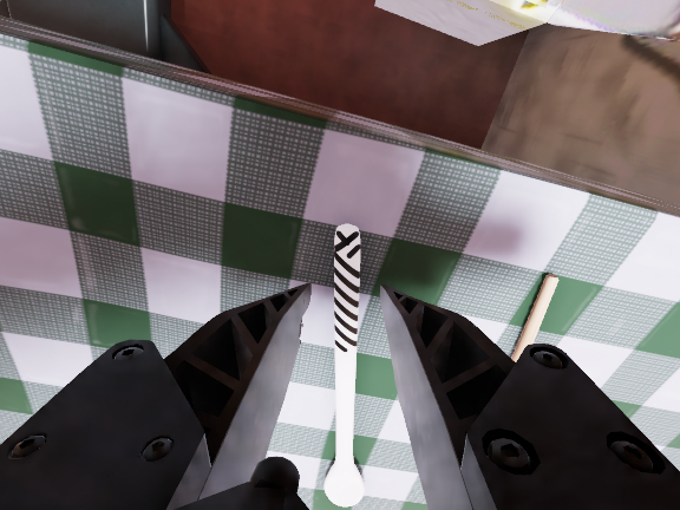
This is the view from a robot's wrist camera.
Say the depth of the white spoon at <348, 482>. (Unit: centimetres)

18.7 centimetres

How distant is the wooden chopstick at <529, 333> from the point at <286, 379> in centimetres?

10.4 centimetres

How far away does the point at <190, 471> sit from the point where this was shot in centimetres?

3.8 centimetres

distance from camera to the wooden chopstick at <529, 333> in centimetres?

13.1 centimetres

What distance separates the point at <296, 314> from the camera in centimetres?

9.5 centimetres

